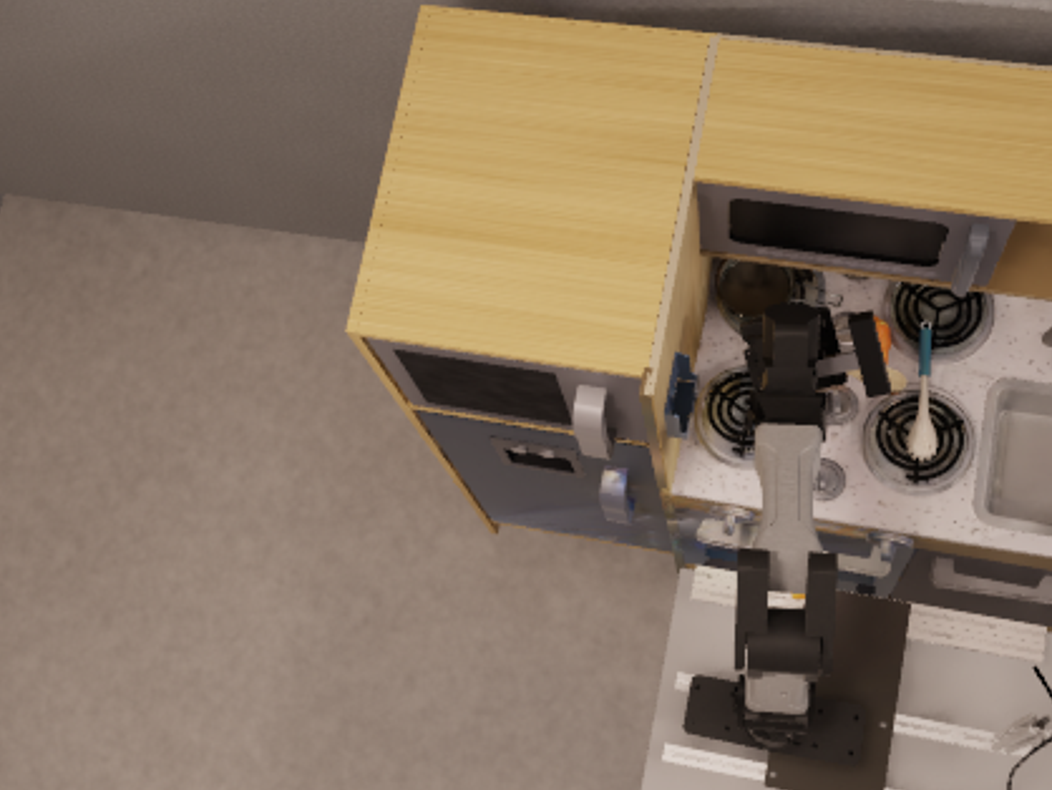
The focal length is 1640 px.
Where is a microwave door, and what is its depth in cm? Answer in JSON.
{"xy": [955, 260], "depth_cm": 172.4}
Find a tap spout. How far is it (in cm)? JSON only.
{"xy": [1048, 340], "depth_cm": 185.6}
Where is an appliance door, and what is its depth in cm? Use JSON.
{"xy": [497, 383], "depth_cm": 175.7}
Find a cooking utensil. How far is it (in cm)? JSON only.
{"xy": [919, 444], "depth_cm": 194.4}
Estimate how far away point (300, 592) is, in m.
2.720
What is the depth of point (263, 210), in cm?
276.9
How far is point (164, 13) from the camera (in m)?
2.111
